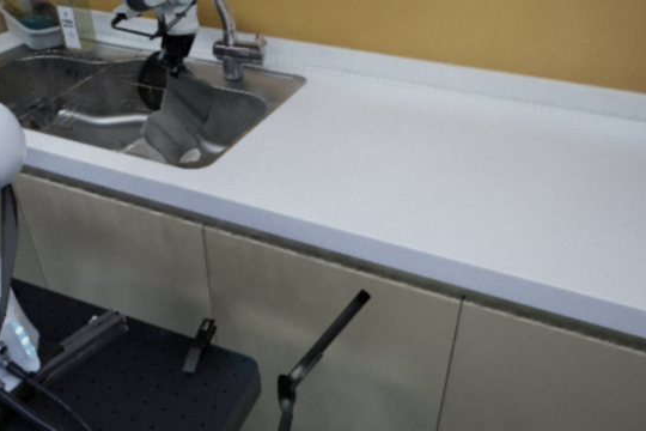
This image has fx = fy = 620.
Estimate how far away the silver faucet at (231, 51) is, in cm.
147.6
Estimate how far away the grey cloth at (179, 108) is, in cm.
141.3
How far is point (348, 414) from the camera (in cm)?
124.9
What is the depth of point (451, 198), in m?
1.048
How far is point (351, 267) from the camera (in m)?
1.041
